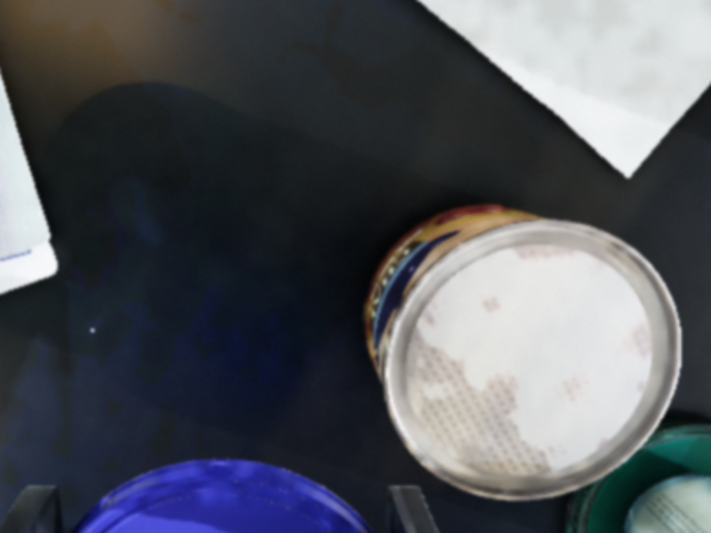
Along the viewing direction, how far away is the cylindrical container at (392, 324)? (in inches) Tell me briefly.
About 7.9 inches from the camera.
How far from the camera would you say the point at (617, 294) is? (in inches) Tell me briefly.
Maybe 8.2 inches.
How far back from the lens is the point at (338, 371)? (in inches) Tell me briefly.
Somewhere near 10.5 inches.
closest to cam between the point at (259, 418) and the point at (469, 451)? Tell me briefly.
The point at (469, 451), by the look of it.
I want to know how far the point at (161, 53) is from the camera. (in inches) Tell me briefly.
About 9.4 inches from the camera.
How far is the point at (25, 387) from where the picture was taken? (in inches) Answer in a sentence.
I'd say 10.0 inches.
At what distance from the camera does the point at (659, 23) appear? (in inches) Answer in a sentence.
The camera is 9.9 inches from the point at (659, 23).
